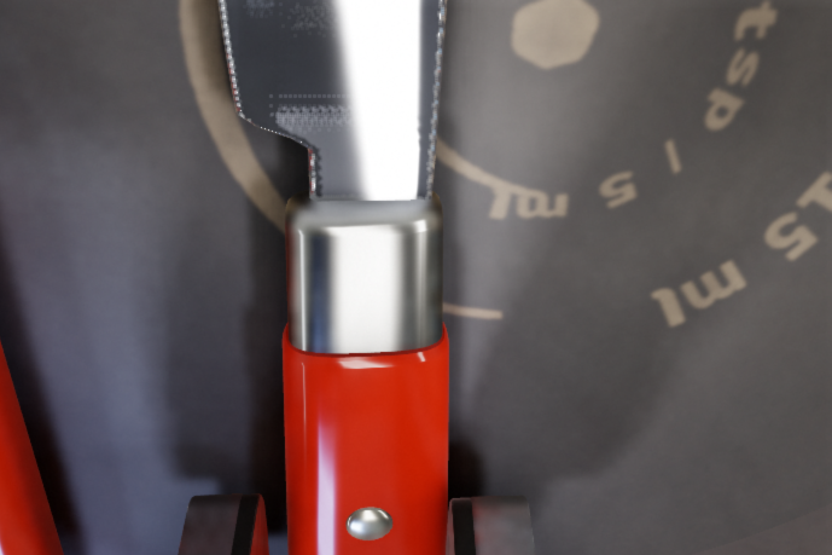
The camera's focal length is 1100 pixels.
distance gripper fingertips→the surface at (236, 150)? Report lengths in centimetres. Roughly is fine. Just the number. 4
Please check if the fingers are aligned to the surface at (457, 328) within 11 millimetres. No.
